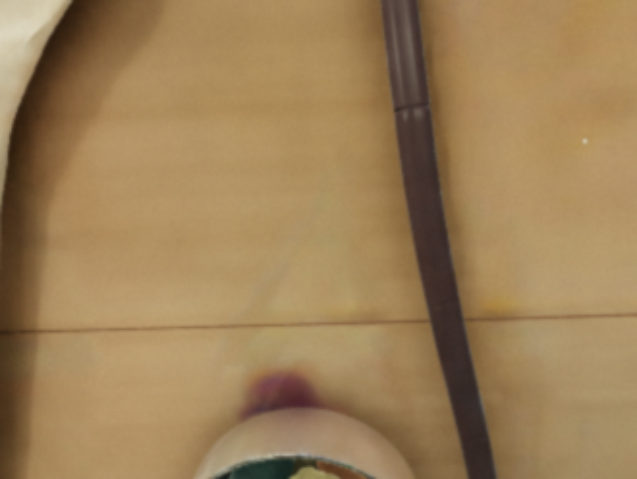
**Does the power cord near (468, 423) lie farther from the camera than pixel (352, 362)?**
no

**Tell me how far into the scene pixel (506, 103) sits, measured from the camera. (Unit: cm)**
The camera is 15.4 centimeters from pixel (506, 103).

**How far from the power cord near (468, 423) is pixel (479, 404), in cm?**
Close to 0.5 centimeters.

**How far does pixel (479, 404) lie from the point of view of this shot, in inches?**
5.8 inches.

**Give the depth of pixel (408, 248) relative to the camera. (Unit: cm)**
Roughly 16.3 centimeters.

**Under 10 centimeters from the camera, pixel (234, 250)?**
no

